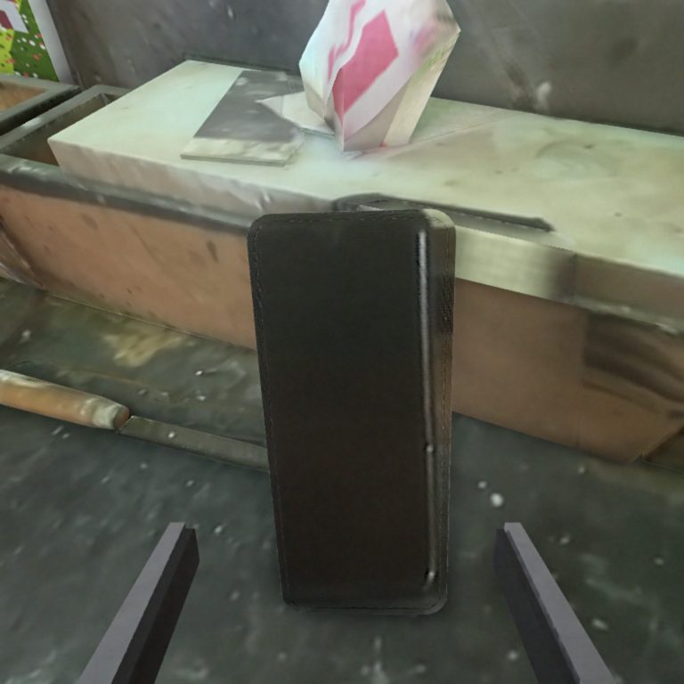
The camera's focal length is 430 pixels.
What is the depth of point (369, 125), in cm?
18.8
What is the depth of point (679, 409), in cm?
19.9
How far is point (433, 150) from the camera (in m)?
0.20
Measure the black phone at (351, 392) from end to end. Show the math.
Physical size ≈ 17.2 cm
Edges: (351, 211), (351, 613)
Size in pixels = 613 − 211 = 402 px
